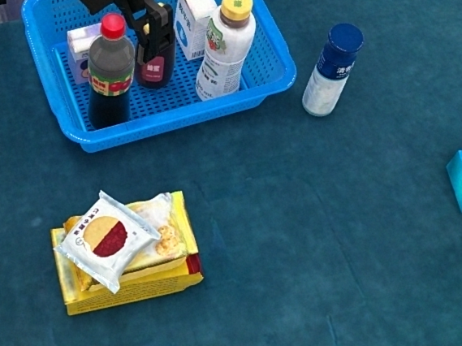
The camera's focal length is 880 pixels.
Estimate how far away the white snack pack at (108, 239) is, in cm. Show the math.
Actual size: about 9.6 cm
Endpoints: (84, 271), (132, 211)
Size in pixels = sqrt((132 - 84)^2 + (271 - 211)^2) = 77 px
Distance = focal length * actual size / size in pixels = 880 * 9.6 / 77 = 109.7 cm
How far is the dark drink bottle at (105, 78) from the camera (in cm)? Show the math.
Actual size: about 6.0 cm
Endpoints: (88, 78), (133, 78)
Size in pixels = 133 - 88 = 45 px
Distance = focal length * actual size / size in pixels = 880 * 6.0 / 45 = 117.3 cm
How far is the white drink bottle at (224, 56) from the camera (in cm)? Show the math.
Actual size: about 5.7 cm
Endpoints: (204, 52), (244, 60)
Size in pixels = sqrt((244 - 204)^2 + (60 - 52)^2) = 41 px
Distance = focal length * actual size / size in pixels = 880 * 5.7 / 41 = 122.3 cm
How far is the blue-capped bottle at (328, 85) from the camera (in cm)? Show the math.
Actual size: about 4.9 cm
Endpoints: (310, 78), (341, 91)
Size in pixels = sqrt((341 - 310)^2 + (91 - 78)^2) = 34 px
Distance = focal length * actual size / size in pixels = 880 * 4.9 / 34 = 126.8 cm
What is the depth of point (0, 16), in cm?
182.6
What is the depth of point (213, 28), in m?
1.184
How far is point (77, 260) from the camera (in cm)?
104.8
